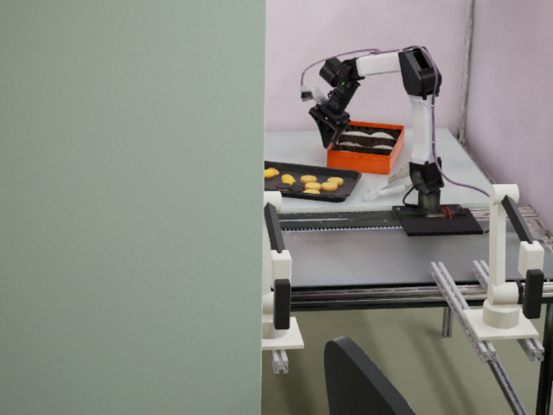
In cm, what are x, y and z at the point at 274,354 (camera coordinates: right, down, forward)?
(-0.5, 32.1, 290.2)

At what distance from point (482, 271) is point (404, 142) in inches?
44.01

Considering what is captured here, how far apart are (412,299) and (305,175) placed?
804 mm

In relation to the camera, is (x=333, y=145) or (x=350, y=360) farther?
(x=333, y=145)

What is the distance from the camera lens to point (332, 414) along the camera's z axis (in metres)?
2.473

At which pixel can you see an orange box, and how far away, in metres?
(358, 163), 4.101 metres

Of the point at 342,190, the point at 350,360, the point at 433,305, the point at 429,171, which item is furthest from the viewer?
the point at 342,190

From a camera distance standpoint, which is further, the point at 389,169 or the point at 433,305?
the point at 389,169

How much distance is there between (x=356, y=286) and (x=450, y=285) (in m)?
0.293

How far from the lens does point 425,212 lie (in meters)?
3.740

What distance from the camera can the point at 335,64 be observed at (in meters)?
3.884

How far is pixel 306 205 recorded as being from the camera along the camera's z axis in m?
3.840

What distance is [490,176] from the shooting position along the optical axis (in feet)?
13.906

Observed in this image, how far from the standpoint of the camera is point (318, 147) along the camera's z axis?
4.325 meters

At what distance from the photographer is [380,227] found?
12.123 feet

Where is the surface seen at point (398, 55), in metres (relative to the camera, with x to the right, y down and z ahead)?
(0.335, -0.415, 3.650)

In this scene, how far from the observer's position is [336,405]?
2.427 metres

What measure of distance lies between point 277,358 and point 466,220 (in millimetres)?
1032
